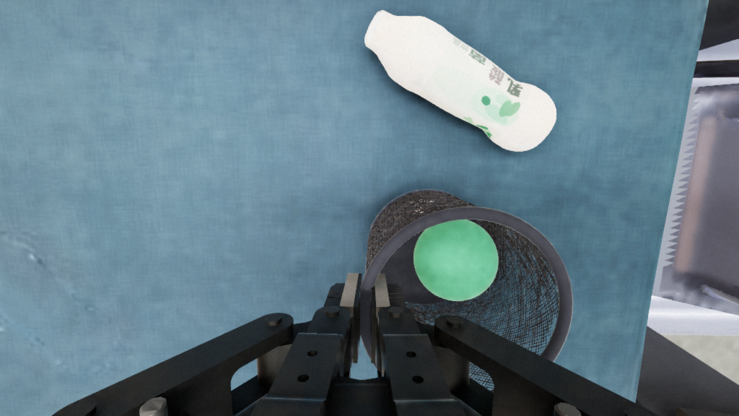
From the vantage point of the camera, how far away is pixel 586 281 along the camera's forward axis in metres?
0.240

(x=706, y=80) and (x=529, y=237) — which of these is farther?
(x=706, y=80)

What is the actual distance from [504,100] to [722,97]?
348 millimetres

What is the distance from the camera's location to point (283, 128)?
223mm

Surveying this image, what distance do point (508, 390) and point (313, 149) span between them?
18.1cm

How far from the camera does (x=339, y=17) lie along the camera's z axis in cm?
21.0

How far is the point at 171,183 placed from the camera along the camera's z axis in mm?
230

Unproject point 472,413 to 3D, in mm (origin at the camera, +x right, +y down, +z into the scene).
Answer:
(22, 44, 70)

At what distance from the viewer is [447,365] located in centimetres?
10.1

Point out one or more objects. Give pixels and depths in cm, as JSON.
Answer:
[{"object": "black mesh cup", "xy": [394, 232], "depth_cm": 14.8}, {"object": "white bottle", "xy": [478, 81], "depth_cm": 18.1}]

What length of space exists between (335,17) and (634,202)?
238mm

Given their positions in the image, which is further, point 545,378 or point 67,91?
point 67,91

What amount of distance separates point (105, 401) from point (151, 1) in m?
0.236

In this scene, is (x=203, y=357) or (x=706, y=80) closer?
(x=203, y=357)

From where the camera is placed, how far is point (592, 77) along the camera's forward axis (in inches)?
8.47

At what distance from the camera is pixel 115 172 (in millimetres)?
229

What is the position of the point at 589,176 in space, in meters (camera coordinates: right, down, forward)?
(0.151, -0.022, 0.227)

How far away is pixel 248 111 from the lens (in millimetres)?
221
